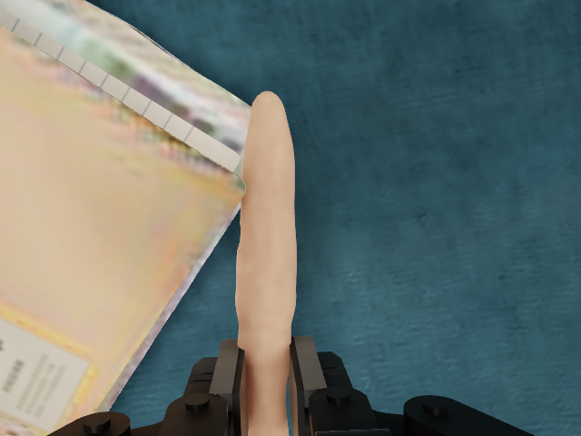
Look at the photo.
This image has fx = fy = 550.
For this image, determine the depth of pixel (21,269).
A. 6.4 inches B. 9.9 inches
A. 6.4 inches
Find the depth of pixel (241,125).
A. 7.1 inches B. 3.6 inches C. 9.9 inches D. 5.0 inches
A. 7.1 inches
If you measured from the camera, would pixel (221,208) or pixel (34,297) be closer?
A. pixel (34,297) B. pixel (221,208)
B. pixel (221,208)
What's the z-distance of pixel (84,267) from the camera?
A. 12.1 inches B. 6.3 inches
B. 6.3 inches
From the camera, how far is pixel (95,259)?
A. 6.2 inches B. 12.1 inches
A. 6.2 inches
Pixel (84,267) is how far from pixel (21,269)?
0.8 inches
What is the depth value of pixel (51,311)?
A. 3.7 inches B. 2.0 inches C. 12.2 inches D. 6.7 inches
D. 6.7 inches
